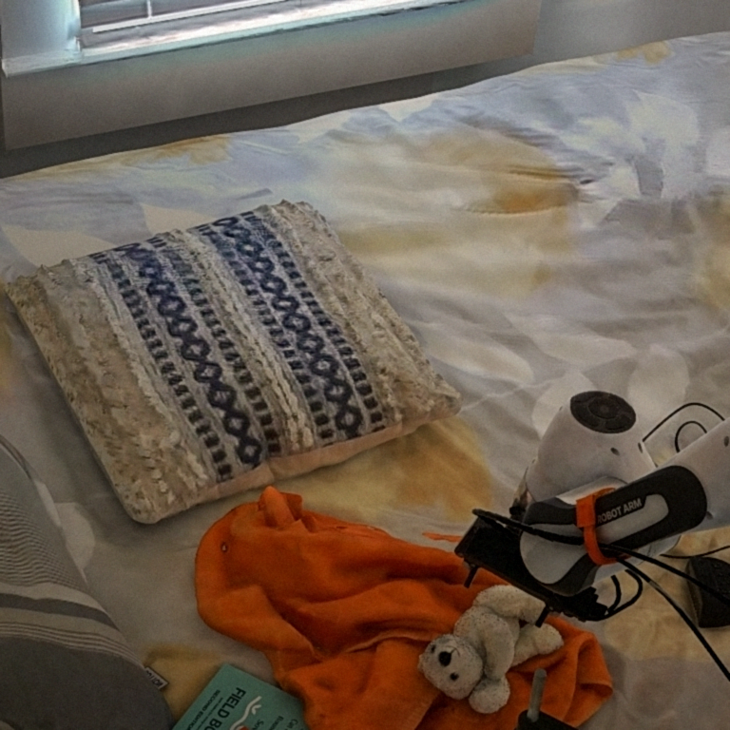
how much deeper in the frame is point (247, 182) than the white stuffed toy located at (455, 663)
I need it in meters. 0.81
how much deeper in the frame is point (495, 86) than the blue patterned pillow located at (219, 357)
I need it in meters. 0.76
I need the actual distance from the white stuffed toy located at (455, 663) to the blue patterned pillow located at (219, 357), not the on-screen one. I need it in meters. 0.59
am i right that point (196, 590) is further from camera than point (330, 143) no
